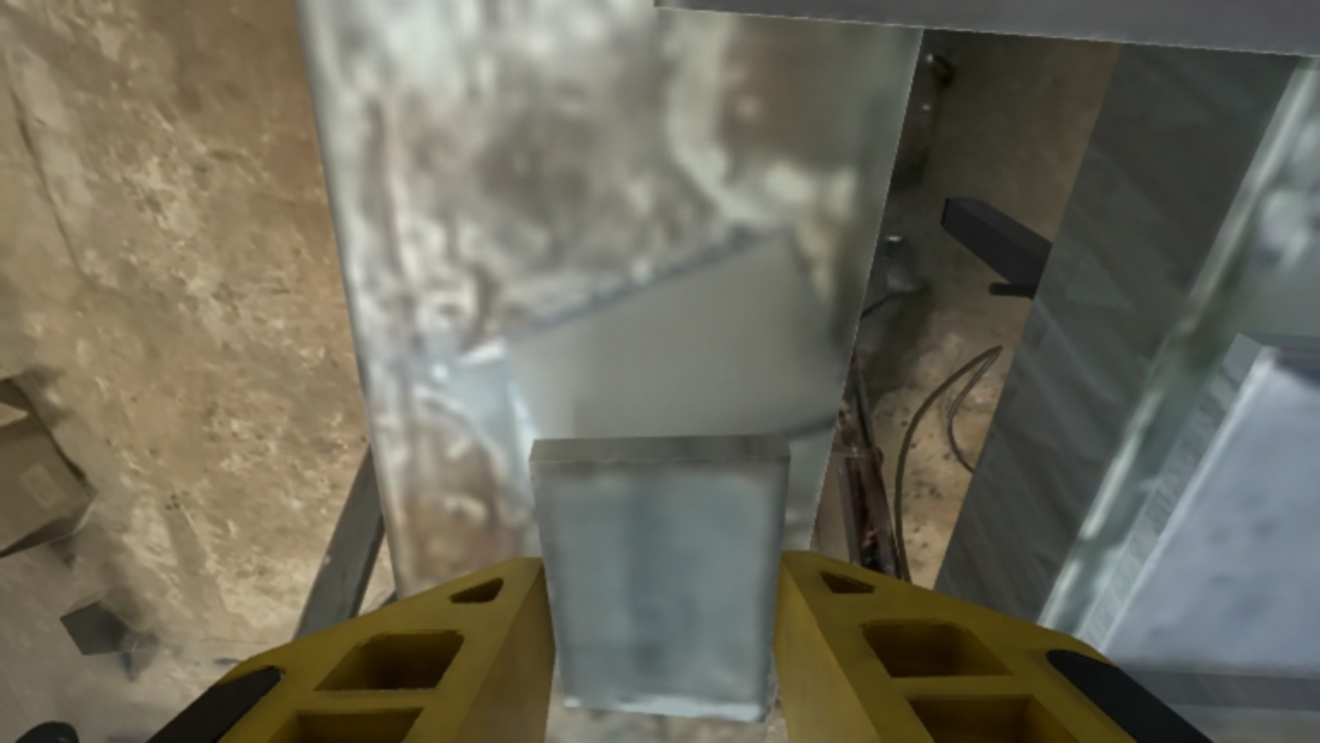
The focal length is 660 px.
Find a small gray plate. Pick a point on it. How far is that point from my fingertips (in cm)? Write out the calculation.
Where the fingertips would meet: at (662, 583), depth: about 9.4 cm
Small gray plate: at (617, 539), depth: about 8.4 cm
Forward = object depth - fingertip depth = 8.4 - 9.4 = -1.0 cm
Right of the fingertips: about -0.6 cm
Down from the fingertips: about -0.9 cm
Total distance = sqrt(forward^2 + right^2 + down^2) = sqrt((-1.0)^2 + (-0.6)^2 + (-0.9)^2) = 1.5 cm
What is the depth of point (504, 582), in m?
0.081
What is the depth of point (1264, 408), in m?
0.094
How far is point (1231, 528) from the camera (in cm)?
10.4
